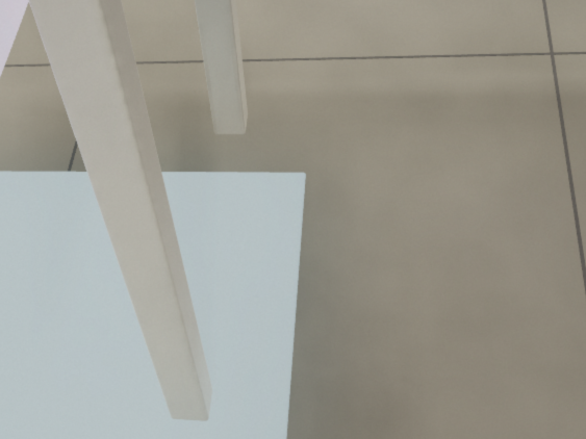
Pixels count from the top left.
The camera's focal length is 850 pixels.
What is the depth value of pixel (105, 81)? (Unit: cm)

49.2

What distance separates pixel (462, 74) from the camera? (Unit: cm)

114.6

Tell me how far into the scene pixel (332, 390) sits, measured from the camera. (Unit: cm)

86.5

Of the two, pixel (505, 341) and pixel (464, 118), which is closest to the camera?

pixel (505, 341)

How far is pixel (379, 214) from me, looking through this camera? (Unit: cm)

100.7

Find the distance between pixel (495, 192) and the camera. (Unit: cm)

102.0

